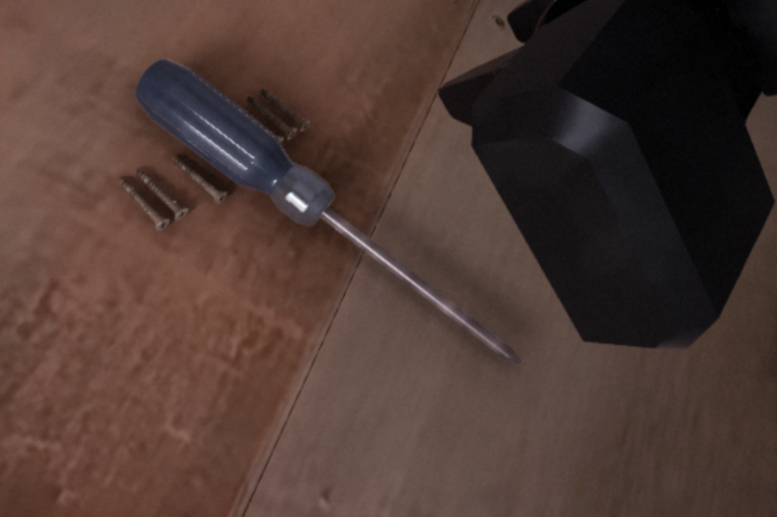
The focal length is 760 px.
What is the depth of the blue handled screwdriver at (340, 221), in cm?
32.8
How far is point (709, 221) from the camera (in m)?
0.137
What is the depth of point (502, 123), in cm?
13.3
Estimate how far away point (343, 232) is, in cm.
33.5
